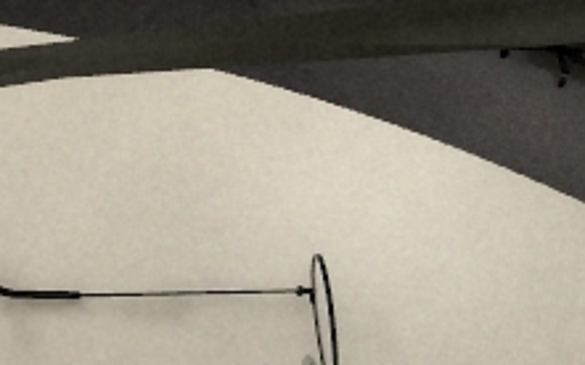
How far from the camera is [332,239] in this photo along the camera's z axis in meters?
0.289

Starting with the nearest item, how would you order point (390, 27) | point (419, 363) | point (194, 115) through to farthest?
1. point (390, 27)
2. point (419, 363)
3. point (194, 115)

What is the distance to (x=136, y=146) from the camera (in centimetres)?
32.3

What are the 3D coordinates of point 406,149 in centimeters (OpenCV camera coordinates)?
(7.5, -2.2, 38.3)

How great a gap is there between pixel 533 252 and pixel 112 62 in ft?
1.047

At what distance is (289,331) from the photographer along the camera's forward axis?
9.26 inches

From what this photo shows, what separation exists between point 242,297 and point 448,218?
5.28 inches

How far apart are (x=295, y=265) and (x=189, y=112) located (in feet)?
0.461

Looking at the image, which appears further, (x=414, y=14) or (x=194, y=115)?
(x=194, y=115)

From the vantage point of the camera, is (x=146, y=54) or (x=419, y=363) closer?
(x=146, y=54)

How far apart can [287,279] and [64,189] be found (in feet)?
0.358

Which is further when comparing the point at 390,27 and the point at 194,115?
the point at 194,115

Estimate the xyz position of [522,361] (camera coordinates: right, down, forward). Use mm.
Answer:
(97, 74, 244)

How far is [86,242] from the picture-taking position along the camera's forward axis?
0.842 feet

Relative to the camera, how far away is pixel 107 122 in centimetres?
33.7

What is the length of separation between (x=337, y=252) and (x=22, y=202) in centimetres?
13.8

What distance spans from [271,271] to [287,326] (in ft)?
0.103

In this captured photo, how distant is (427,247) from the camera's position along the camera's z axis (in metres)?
0.298

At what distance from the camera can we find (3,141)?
0.305 meters

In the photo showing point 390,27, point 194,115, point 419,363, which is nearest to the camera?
point 390,27

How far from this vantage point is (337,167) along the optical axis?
34.6cm

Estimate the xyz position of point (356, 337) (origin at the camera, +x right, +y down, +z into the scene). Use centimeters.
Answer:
(2.6, 6.1, 23.9)

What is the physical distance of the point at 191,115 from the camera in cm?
36.4
